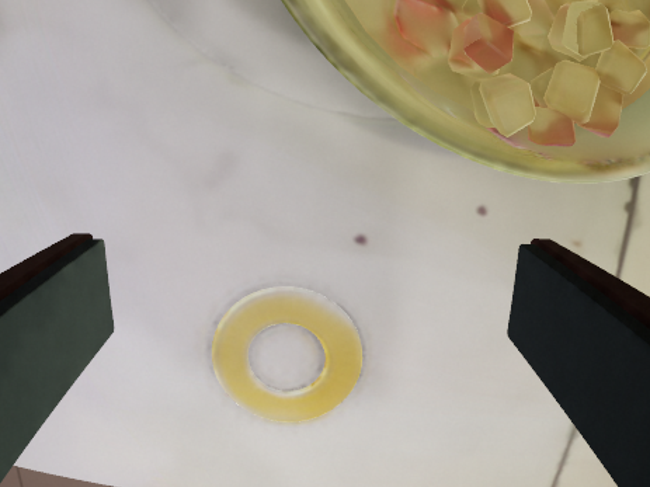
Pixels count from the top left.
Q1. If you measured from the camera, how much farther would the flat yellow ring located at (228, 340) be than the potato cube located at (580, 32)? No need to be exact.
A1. 3 inches

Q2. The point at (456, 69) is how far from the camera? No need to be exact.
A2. 7 inches

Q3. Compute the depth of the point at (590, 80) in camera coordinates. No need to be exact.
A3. 7 inches

